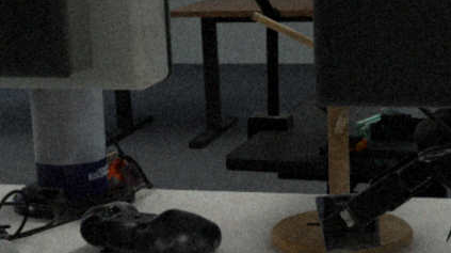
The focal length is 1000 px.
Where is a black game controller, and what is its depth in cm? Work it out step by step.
Location: (107, 221)
Endpoints: (80, 224), (221, 236)
Size in pixels = sqrt((221 - 80)^2 + (236 - 224)^2) = 142 px
Real size: about 15.7 cm
Distance = focal length * real size / size in pixels = 1000 * 15.7 / 142 = 110.6 cm
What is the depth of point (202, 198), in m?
1.351
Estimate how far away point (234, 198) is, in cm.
134.5
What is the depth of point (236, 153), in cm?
155.7
